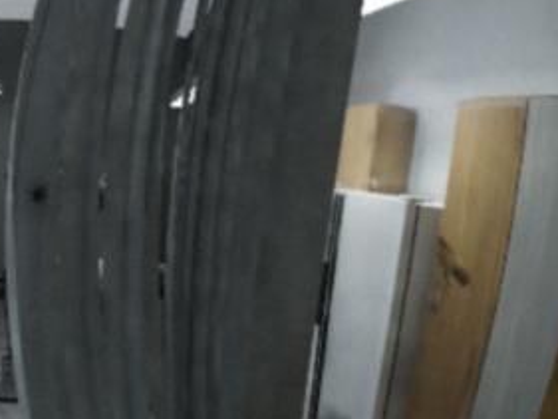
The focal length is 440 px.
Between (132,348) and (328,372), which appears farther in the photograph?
(328,372)

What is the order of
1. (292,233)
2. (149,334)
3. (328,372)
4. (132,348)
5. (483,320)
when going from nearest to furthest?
1. (149,334)
2. (132,348)
3. (292,233)
4. (483,320)
5. (328,372)

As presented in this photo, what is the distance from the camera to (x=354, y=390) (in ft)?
6.520

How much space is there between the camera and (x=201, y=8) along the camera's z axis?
3.356 ft

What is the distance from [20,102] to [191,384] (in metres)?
0.790

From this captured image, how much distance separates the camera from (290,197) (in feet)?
3.885

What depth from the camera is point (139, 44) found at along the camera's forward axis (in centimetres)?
97.2

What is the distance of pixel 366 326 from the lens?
1.944m

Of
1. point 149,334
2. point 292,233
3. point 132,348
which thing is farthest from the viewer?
point 292,233

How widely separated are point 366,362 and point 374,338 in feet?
0.445

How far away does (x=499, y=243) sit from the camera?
146.5cm

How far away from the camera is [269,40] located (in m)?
1.089

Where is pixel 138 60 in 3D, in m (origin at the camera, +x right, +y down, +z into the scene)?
(-0.338, -0.353, 0.977)

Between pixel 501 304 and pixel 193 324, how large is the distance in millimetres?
1084

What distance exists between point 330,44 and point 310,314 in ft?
2.502

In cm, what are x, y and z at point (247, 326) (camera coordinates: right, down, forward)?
(-8.6, 30.1, 111.8)

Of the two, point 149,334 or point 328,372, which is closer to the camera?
point 149,334

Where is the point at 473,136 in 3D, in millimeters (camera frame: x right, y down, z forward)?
(761, -310, 1626)

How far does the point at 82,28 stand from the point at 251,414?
1.125 metres

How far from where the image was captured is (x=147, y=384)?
0.951 meters

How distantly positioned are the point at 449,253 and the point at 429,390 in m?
0.608

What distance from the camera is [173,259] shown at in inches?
40.56

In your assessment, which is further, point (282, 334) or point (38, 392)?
point (282, 334)
